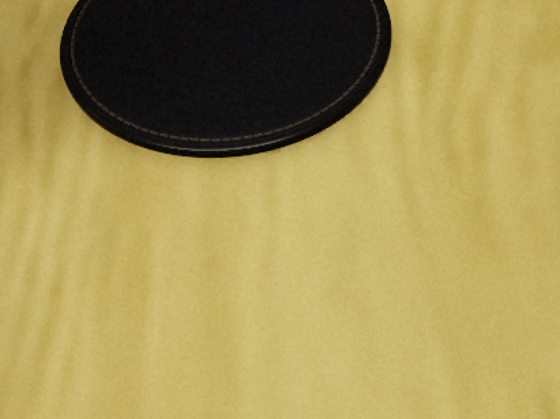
Prompt: Depth to the surface at (76,139), please. Answer in millimetres.
Response: Estimated at 263mm.

Prompt: Depth to the surface at (97,136), please. Answer in millimetres.
Response: Estimated at 263mm.

Prompt: Depth to the surface at (180,260), please. Answer in millimetres.
Response: Estimated at 232mm.

